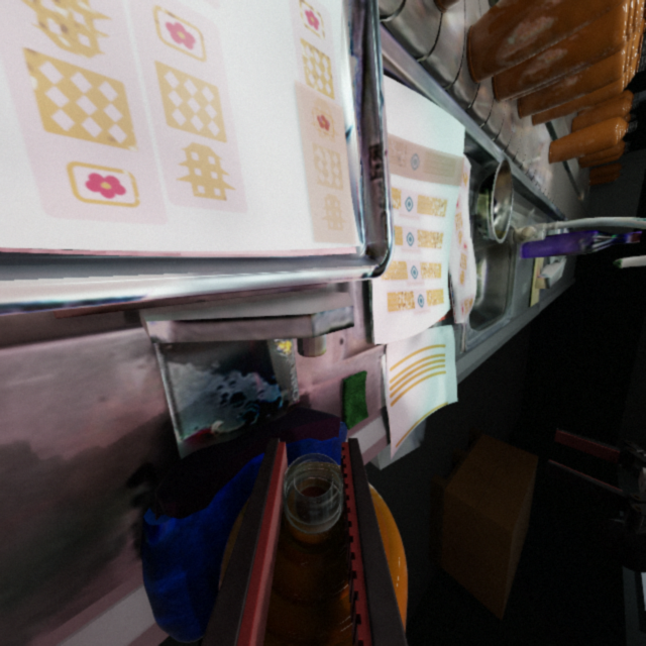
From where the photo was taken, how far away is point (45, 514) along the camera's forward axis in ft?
0.448

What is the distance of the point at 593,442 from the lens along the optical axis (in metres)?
0.375

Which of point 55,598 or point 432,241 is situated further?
point 432,241

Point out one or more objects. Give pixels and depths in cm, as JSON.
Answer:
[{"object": "green sponge", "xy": [354, 402], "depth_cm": 30.0}, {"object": "steel bowl", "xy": [491, 209], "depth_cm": 45.6}, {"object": "gold stripe sheet", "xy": [430, 382], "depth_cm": 42.3}]

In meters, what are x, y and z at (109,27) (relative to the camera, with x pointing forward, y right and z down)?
(0.097, -0.090, -0.125)

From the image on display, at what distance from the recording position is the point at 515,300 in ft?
2.775

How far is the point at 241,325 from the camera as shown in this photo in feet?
0.284

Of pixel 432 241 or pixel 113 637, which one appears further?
pixel 432 241

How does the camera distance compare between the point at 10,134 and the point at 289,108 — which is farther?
the point at 289,108

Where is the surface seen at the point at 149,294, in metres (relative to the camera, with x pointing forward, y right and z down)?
(0.100, -0.076, -0.013)

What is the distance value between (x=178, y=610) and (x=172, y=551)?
0.132 ft

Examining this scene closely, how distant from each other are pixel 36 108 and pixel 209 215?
6.3 cm

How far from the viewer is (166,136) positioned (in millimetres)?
111

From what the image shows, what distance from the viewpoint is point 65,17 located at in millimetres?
89

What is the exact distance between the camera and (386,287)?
29.8 centimetres

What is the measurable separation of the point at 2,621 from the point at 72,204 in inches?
9.24

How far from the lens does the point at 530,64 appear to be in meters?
0.395

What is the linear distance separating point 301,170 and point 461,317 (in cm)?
43.4
